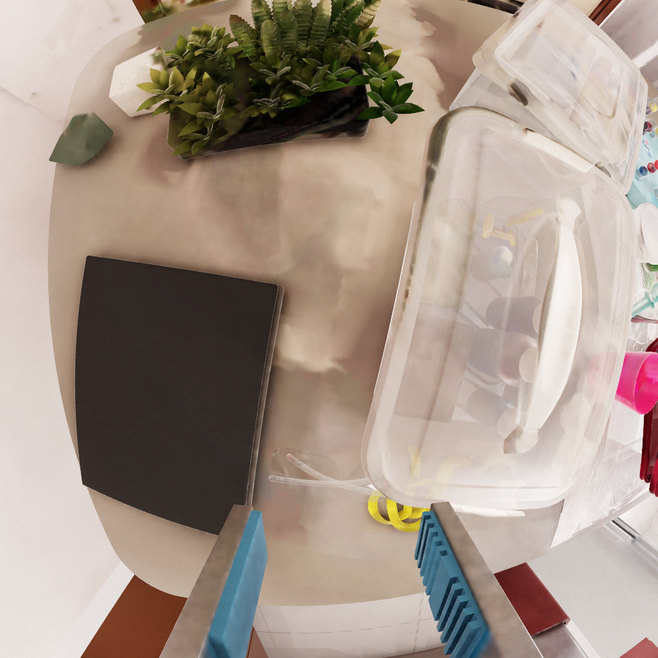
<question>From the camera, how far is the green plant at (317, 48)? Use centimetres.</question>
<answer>I'd estimate 19.8 cm.</answer>
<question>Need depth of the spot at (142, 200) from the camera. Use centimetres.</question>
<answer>27.1 cm, roughly.</answer>
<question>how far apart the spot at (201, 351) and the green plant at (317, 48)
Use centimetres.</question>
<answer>I'd say 28.3 cm.</answer>
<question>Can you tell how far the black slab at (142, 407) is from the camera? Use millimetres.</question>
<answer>Maybe 266 mm.</answer>
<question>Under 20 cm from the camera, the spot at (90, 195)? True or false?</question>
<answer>False</answer>
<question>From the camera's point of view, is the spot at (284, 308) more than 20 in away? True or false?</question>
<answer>False</answer>
